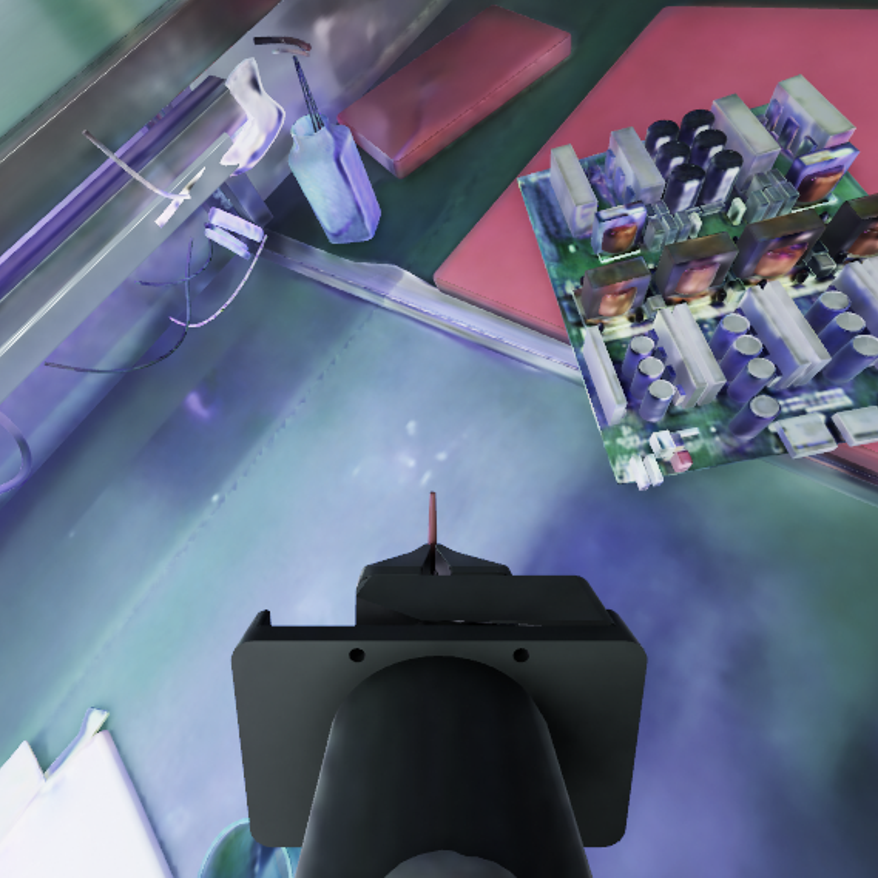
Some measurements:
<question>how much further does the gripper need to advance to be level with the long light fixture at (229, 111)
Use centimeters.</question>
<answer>9.4 centimeters ahead.</answer>
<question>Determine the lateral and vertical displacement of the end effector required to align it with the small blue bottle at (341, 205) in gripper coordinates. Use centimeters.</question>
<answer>It's 9.9 centimeters to the left and 24.8 centimeters up.</answer>
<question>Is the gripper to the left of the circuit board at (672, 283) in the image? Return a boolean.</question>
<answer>true</answer>
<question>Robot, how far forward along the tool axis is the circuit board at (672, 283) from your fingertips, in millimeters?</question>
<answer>About 167 millimeters.</answer>
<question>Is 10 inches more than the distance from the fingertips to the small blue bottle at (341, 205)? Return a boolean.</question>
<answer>false</answer>
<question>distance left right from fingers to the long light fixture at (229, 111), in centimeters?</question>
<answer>Looks like 11.7 centimeters to the left.</answer>
